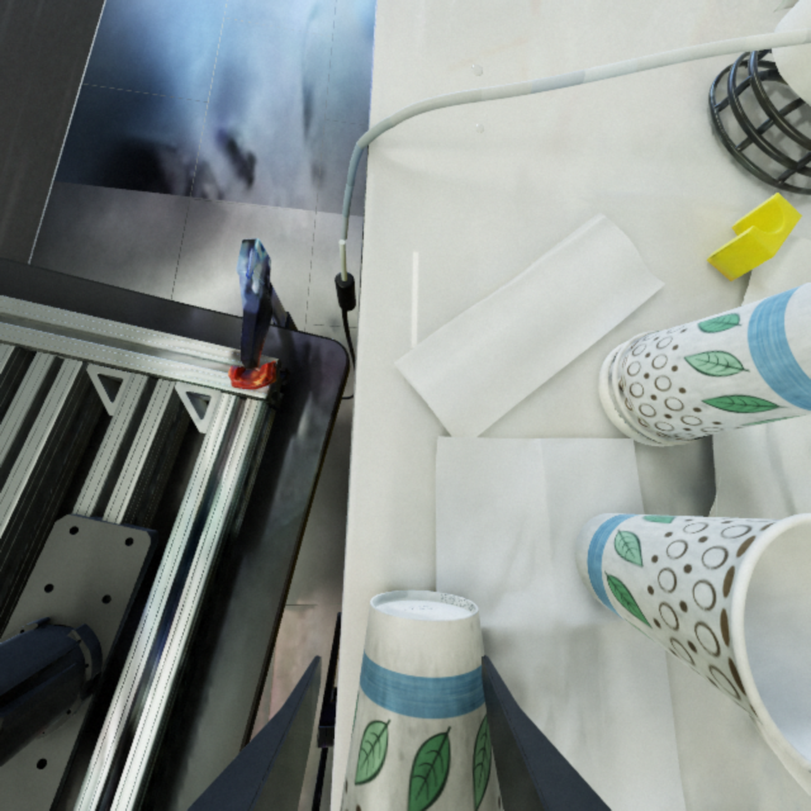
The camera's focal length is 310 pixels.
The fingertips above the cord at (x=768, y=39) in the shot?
Nope
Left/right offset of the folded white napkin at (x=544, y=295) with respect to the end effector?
Right by 11.2 centimetres
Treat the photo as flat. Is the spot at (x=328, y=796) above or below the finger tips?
Below
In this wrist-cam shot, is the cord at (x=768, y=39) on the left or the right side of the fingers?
Right
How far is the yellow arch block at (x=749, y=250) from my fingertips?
40.0 centimetres
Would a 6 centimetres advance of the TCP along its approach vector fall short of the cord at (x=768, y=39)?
Nope
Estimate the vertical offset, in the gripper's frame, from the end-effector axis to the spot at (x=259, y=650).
Down by 7.9 centimetres
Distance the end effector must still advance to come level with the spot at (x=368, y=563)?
6.0 centimetres
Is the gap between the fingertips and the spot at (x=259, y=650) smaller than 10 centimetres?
Nope
